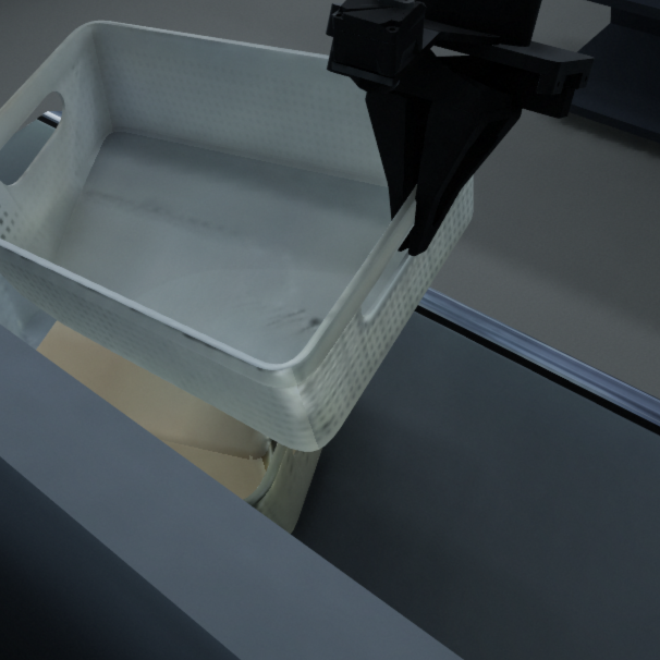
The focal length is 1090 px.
Along the camera's viewing axis, the surface at [368, 282] is 17.9 inches out.
Given the white basket seen at [279, 215] and the surface at [488, 148], the farther one from the lens is the white basket seen at [279, 215].
The segment joining the surface at [11, 190] and the white basket seen at [279, 215] has a length of 5.7 inches.
The camera is separated from the surface at [11, 190] by 22.9 inches.
Going straight from the surface at [368, 282] to the surface at [106, 154] covers 10.7 inches.
The actual distance between the surface at [47, 272] and the surface at [124, 240] is close to 4.6 inches.
